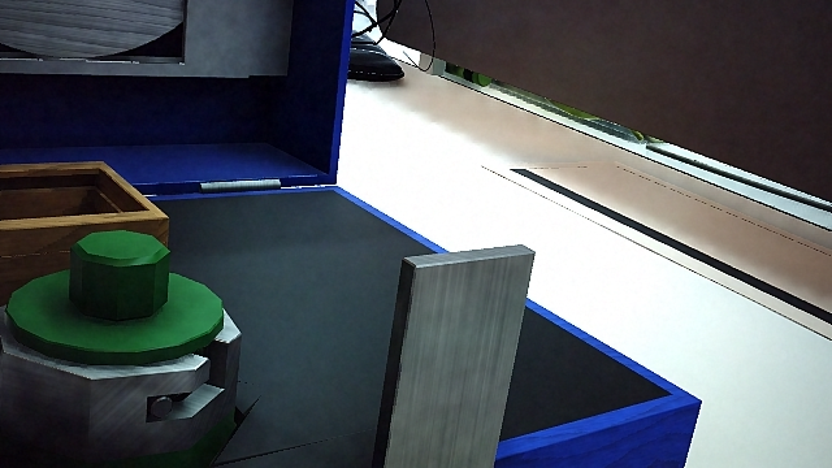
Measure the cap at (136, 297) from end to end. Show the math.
Real size ≈ 3.7 cm
Edges: (10, 297), (218, 297)
Apparent size = 218 - 10 = 208 px
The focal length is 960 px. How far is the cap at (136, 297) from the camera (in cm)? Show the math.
Depth = focal length × real size / apparent size = 960 × 3.7 / 208 = 17.1 cm
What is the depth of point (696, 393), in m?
0.337
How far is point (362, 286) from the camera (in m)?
0.263
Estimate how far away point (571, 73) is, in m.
0.738
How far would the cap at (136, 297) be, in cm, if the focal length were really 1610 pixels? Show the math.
Depth = focal length × real size / apparent size = 1610 × 3.7 / 208 = 28.6 cm
